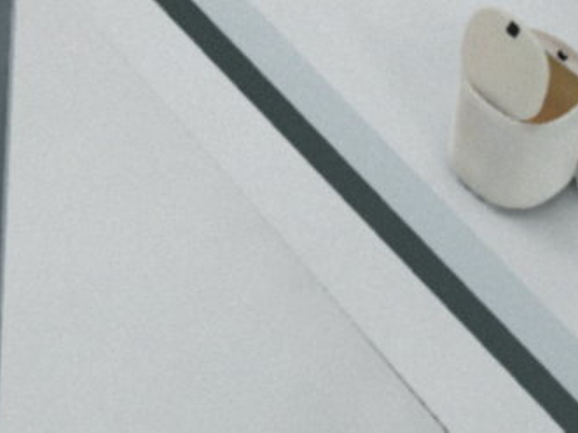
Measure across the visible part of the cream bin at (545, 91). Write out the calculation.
Physical size ≈ 18.7 cm
Edges: (495, 203), (538, 29)
Apparent size = √((538 - 495)² + (203 - 29)²) = 179 px
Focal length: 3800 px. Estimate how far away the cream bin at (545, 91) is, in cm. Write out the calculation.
Depth = focal length × physical size / apparent size = 3800 × 18.7 / 179 = 397.0 cm
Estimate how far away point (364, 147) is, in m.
2.315
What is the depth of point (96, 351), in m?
3.785
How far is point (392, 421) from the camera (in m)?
3.768
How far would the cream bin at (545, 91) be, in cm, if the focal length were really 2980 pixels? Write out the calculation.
Depth = focal length × physical size / apparent size = 2980 × 18.7 / 179 = 311.3 cm
